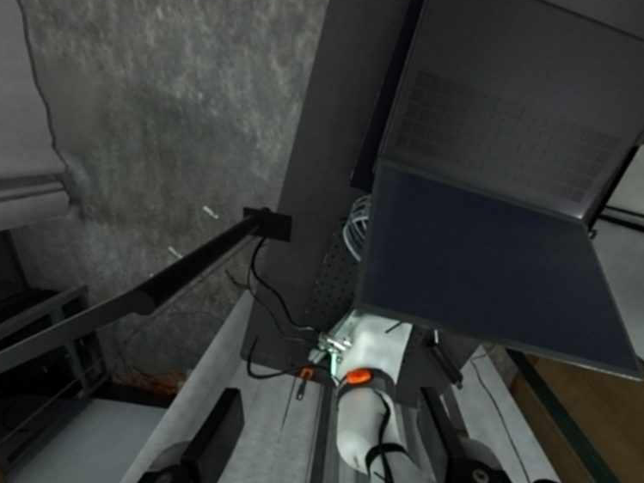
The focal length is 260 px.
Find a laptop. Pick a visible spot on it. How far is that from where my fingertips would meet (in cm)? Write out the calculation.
Where the fingertips would meet: pixel (332, 386), depth ≈ 14.0 cm
Laptop: pixel (463, 264), depth ≈ 31.3 cm
Ahead = object depth − fingertip depth = 31.3 − 14.0 = 17.3 cm
Right of the fingertips ≈ 15.0 cm
Down from the fingertips ≈ -6.4 cm
Distance = √(ahead² + right² + down²) = √(17.3² + 15.0² + (-6.4)²) = 23.8 cm
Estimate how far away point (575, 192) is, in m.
0.393
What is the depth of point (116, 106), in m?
1.346
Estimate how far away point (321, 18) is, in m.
1.177
